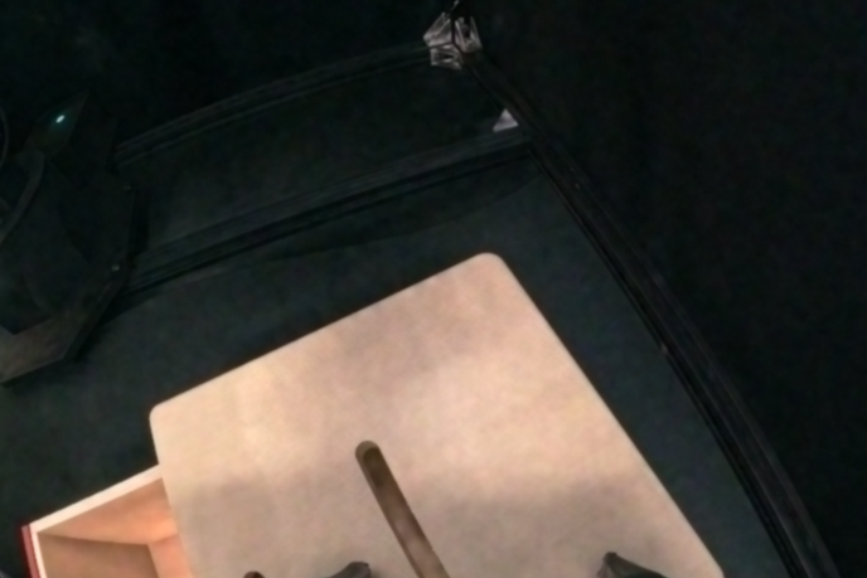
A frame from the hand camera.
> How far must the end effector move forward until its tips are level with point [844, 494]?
49 mm from the fingertips.
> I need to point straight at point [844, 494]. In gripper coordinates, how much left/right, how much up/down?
Go 186 mm right and 46 mm down.
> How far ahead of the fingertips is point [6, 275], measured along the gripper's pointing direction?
It's 101 mm.
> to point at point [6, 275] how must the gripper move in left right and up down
Slide 320 mm left and 56 mm up.
